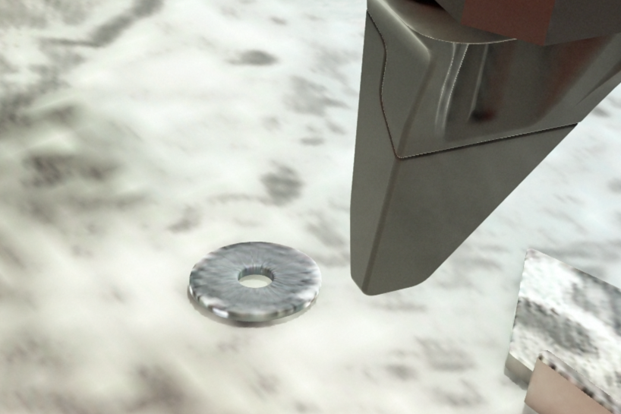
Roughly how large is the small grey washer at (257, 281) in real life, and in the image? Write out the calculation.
True size ~ 2.4 cm
Edge pixels: (189, 281), (321, 281)
Size in the image = 321 - 189 = 132 px
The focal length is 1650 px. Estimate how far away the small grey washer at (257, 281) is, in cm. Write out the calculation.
Depth = focal length * true size / size in the image = 1650 * 2.4 / 132 = 30.0 cm
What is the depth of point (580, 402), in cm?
26.9
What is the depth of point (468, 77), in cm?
20.2
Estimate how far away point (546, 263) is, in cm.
30.2
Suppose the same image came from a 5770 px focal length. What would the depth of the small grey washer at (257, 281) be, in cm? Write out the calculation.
Depth = focal length * true size / size in the image = 5770 * 2.4 / 132 = 104.9 cm
